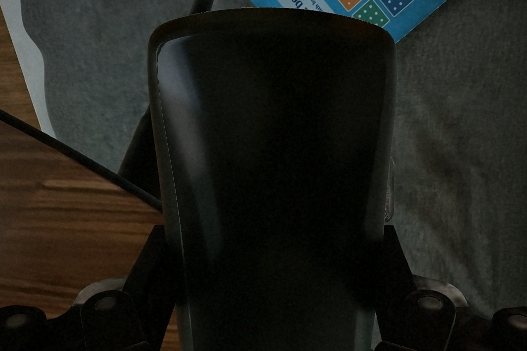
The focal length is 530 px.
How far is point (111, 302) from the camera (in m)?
0.12
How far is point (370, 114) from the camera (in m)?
0.12
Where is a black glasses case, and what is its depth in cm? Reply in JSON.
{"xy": [232, 105], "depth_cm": 12.4}
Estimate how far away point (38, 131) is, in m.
0.22
